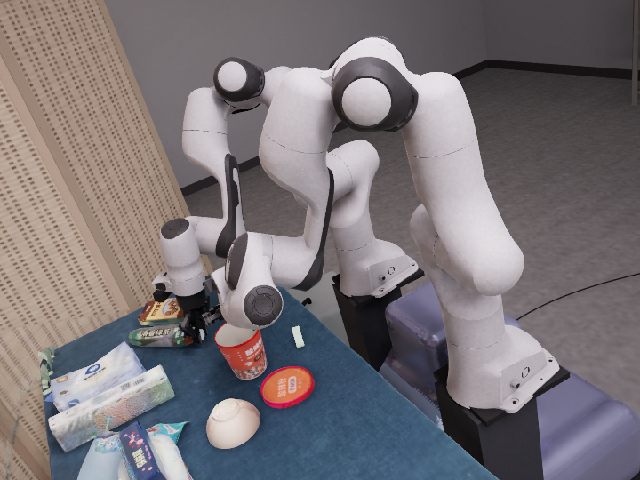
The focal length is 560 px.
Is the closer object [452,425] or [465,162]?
[465,162]

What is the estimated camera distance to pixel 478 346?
3.321ft

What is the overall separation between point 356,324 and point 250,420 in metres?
0.463

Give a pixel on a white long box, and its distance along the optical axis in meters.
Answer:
(156, 391), 1.310 meters

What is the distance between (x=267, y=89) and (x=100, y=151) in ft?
2.390

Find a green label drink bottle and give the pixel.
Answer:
(165, 337)

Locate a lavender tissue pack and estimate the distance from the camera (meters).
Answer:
(66, 391), 1.302 meters

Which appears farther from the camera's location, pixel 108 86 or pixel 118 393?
pixel 108 86

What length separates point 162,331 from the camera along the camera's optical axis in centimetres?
150.3

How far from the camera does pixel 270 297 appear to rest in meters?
0.965

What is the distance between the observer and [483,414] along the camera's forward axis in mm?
1054

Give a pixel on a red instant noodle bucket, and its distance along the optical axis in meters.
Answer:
(243, 344), 1.267 meters

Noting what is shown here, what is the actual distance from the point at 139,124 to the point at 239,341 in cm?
99.0

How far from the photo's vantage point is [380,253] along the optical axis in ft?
4.836

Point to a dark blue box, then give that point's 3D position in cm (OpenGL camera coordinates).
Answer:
(131, 440), at (-34.7, -36.8, -102.0)

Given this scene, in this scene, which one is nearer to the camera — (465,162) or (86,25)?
(465,162)

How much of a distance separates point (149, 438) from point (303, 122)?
66.4 cm

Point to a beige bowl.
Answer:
(232, 428)

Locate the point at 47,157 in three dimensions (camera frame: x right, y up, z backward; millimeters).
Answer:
(-783, 236, -1594)

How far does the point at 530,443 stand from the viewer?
1146 mm

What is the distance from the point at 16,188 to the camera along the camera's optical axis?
158.5cm

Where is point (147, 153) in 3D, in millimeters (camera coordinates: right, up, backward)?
(-622, 312, -1997)

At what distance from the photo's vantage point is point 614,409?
1401 mm
